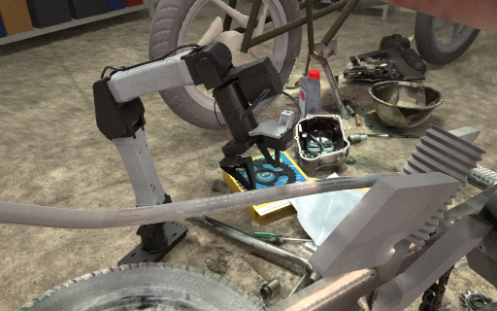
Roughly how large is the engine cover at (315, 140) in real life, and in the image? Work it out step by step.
True size ≈ 17.5 cm
Endpoints: (297, 146), (344, 133)
Apparent size = √((344 − 297)² + (146 − 133)²) = 49 px
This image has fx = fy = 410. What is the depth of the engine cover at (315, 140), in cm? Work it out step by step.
Depth = focal length × true size / apparent size = 410 × 17.5 / 49 = 146.4 cm
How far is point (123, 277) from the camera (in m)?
0.828
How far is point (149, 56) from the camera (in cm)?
129.4
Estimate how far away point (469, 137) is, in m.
0.504
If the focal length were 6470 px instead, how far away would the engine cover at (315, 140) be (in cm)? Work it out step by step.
Depth = focal length × true size / apparent size = 6470 × 17.5 / 49 = 2310.7 cm
